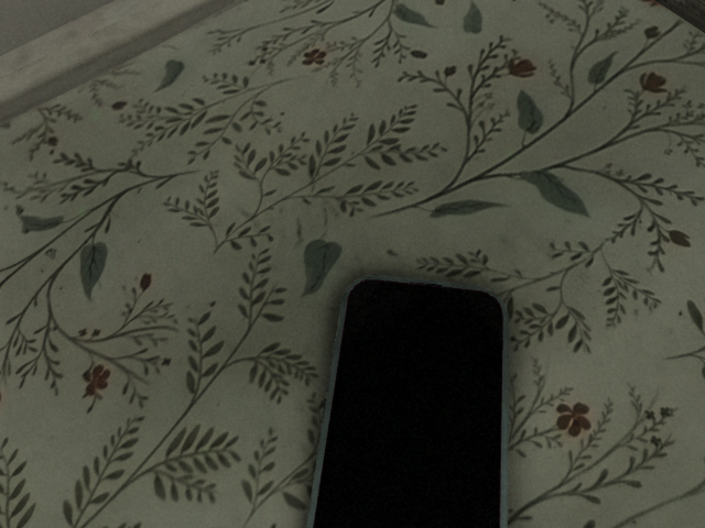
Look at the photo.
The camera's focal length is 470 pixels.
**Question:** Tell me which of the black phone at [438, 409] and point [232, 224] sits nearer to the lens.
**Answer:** the black phone at [438, 409]

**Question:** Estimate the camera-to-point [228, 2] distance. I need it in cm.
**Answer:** 34.2 centimeters

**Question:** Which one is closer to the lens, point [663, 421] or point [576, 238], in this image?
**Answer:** point [663, 421]

